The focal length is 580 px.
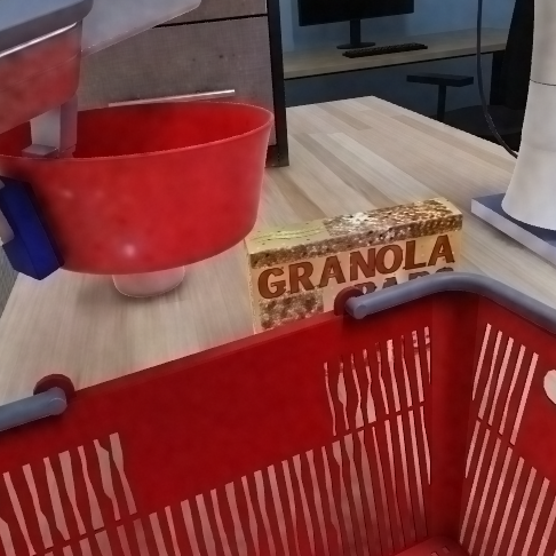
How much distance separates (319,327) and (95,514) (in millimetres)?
200

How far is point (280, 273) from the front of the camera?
413 mm

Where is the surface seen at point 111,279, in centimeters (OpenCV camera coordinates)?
(-19.0, 0.1, 65.2)

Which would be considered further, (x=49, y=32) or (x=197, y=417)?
(x=197, y=417)

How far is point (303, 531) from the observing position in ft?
0.96

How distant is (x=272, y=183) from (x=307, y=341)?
0.67 metres

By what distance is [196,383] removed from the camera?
256 mm

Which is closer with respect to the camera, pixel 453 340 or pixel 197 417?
pixel 197 417

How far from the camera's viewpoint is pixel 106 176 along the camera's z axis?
0.605ft

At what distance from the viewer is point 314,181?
906 mm

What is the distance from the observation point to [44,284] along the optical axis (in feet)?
2.15

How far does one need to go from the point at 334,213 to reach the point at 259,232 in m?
0.37

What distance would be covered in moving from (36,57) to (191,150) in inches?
2.33

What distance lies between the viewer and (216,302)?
58.5cm

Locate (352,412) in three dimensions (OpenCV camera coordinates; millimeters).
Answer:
(37, 66, 292)

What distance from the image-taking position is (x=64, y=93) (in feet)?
0.52

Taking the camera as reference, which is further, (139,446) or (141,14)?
(139,446)
